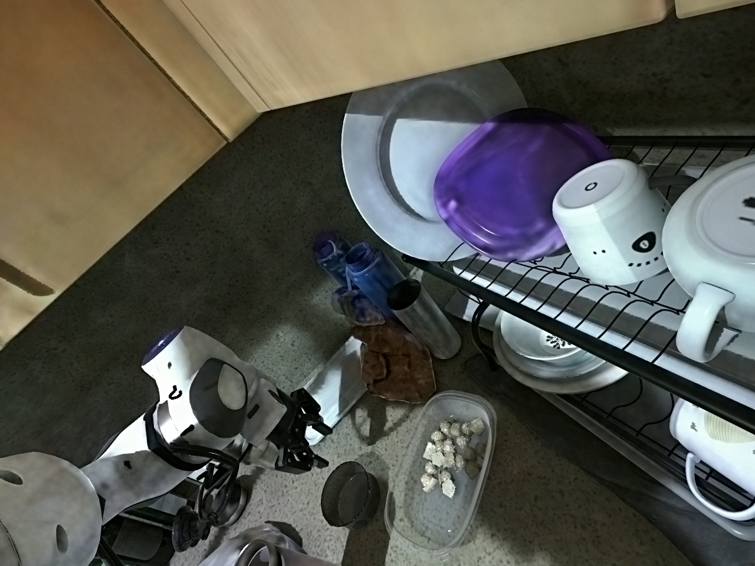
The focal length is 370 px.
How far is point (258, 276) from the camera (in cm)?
87.7
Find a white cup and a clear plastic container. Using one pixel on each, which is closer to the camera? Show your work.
White cup: pixel (613, 193), depth ≈ 31.4 cm
Clear plastic container: pixel (444, 519), depth ≈ 60.0 cm
Depths: 31.4 < 60.0
Closer to the camera: white cup
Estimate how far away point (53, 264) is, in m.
0.446
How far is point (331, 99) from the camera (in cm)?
81.6
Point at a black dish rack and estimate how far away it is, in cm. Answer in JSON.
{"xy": [639, 368], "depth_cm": 27.1}
